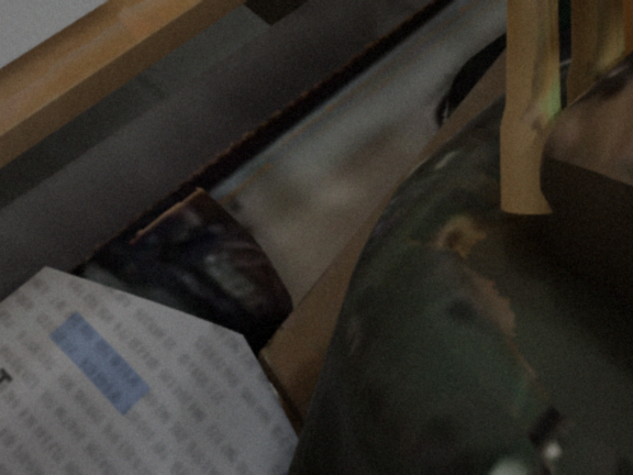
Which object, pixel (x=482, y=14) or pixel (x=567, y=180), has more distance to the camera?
pixel (x=482, y=14)
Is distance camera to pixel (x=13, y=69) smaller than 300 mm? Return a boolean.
false
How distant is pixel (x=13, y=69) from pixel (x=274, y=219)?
137 mm
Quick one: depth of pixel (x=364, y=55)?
716 mm
